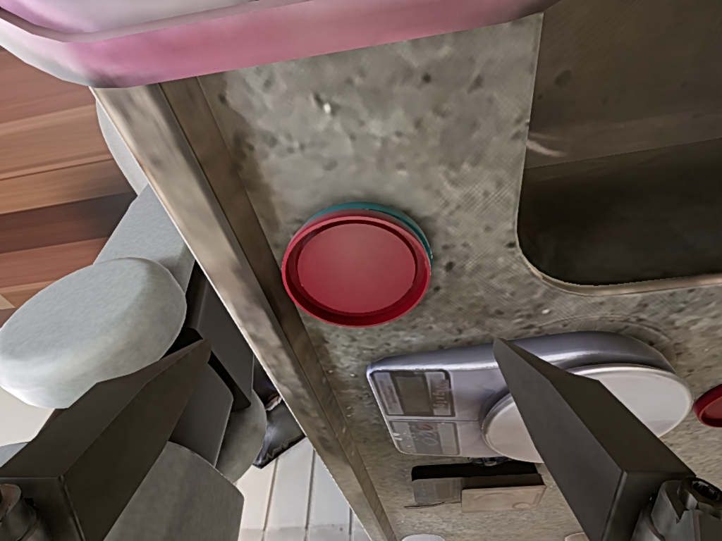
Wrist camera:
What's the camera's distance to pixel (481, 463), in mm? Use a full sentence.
In this image, the depth of pixel (481, 463) is roughly 381 mm.
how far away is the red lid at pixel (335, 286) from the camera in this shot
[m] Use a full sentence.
In camera coordinates, the red lid at pixel (335, 286) has a depth of 0.204 m.
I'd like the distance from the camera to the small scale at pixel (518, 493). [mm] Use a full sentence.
The estimated depth of the small scale at pixel (518, 493) from the camera is 383 mm.
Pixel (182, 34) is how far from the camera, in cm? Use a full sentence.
From the lens, pixel (182, 34) is about 8.3 cm away.
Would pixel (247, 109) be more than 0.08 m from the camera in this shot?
yes
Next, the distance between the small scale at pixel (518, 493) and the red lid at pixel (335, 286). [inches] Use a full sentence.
The vector from the small scale at pixel (518, 493) to the red lid at pixel (335, 286) has a length of 13.8 in.
